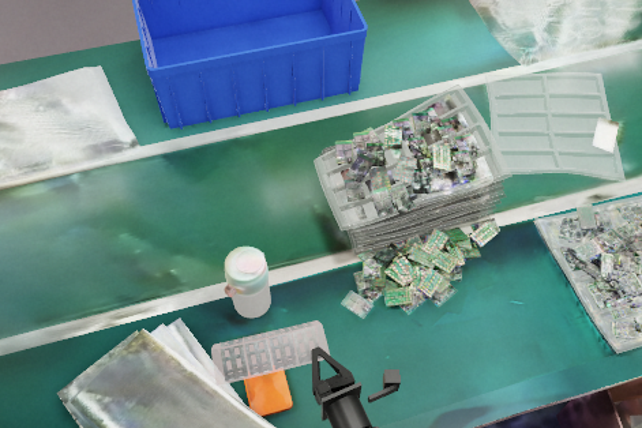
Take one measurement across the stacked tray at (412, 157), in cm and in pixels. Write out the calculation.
True size: about 42.5 cm
Edges: (328, 203), (488, 128)
Size in pixels = sqrt((488 - 328)^2 + (203 - 128)^2) = 177 px
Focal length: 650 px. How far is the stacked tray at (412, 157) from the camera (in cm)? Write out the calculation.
Depth = focal length * true size / size in pixels = 650 * 42.5 / 177 = 156.1 cm
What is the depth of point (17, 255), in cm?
154.4
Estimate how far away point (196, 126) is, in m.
1.776
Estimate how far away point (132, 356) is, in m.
1.360
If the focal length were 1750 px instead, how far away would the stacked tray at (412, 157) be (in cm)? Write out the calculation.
Depth = focal length * true size / size in pixels = 1750 * 42.5 / 177 = 420.2 cm
